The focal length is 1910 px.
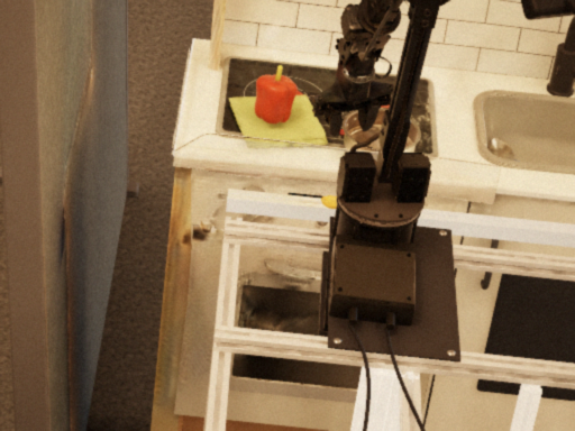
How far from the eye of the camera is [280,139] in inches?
93.06

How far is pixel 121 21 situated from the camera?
10.339ft

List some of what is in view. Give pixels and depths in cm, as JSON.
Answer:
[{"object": "red pepper", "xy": [280, 100], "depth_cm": 236.1}]

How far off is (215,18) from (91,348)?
68.3 cm

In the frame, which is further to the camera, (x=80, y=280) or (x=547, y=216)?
(x=80, y=280)

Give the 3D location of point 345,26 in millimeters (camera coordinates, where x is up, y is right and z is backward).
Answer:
(213, 65, -2152)

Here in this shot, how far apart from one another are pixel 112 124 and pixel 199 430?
63.2 cm

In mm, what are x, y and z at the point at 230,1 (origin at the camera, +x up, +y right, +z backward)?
(283, -75, -2525)

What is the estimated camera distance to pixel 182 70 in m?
3.811

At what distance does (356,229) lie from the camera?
2108 mm

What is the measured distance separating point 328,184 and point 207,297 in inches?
9.24

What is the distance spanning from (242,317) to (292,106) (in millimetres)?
285

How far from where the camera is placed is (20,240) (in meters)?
2.236

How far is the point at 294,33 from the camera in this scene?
2550mm

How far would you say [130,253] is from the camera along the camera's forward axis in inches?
129.65

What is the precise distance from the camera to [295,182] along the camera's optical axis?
7.750 feet

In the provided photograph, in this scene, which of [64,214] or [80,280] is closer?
[64,214]

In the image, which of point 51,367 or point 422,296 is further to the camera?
point 51,367
